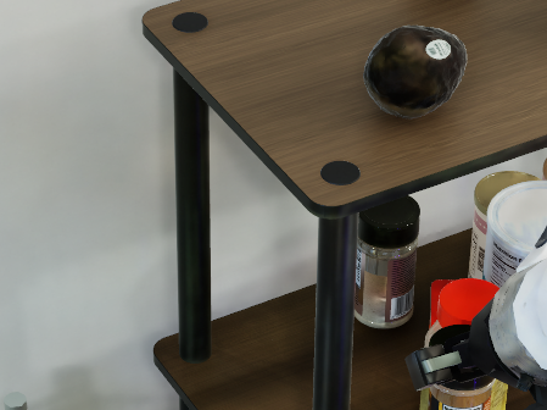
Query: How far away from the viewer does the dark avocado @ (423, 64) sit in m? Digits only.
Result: 1.57
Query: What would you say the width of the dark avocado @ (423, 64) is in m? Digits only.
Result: 0.07
